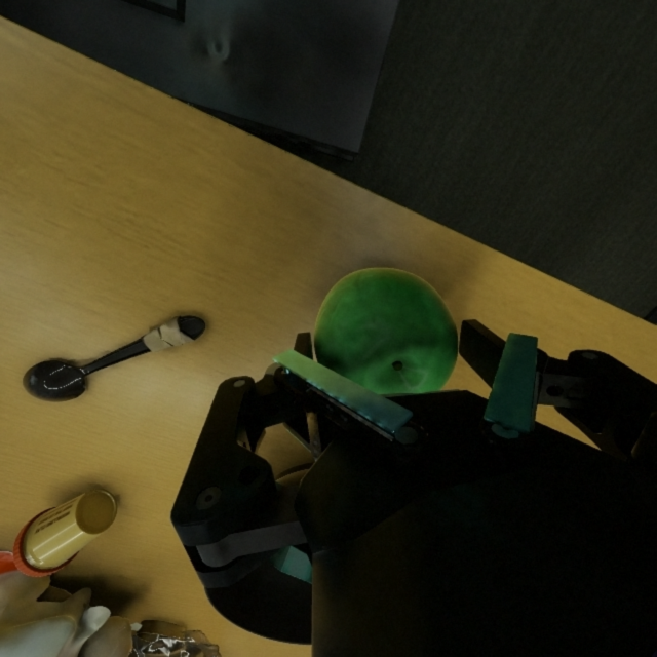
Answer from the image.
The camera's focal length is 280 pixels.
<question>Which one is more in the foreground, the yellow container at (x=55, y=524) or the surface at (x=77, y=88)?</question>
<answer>The surface at (x=77, y=88).</answer>
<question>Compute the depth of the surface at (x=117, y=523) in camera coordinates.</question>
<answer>Around 28cm.</answer>
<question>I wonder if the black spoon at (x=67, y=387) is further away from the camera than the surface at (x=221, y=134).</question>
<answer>Yes.</answer>
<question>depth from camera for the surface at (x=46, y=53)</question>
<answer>Around 14cm.</answer>
